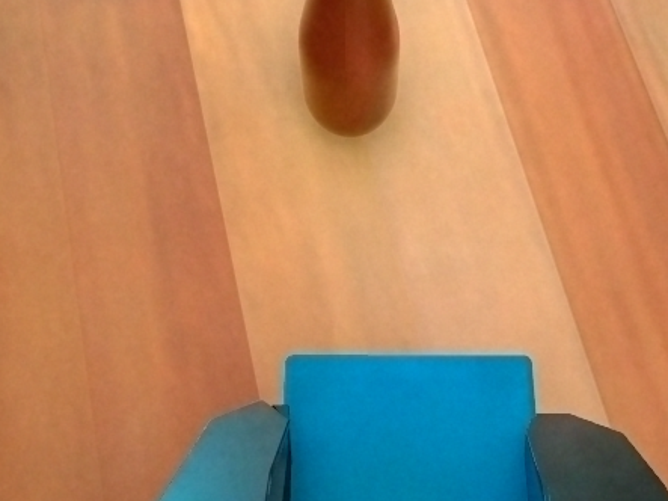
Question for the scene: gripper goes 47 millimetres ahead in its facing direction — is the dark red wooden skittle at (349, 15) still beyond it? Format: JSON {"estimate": true}
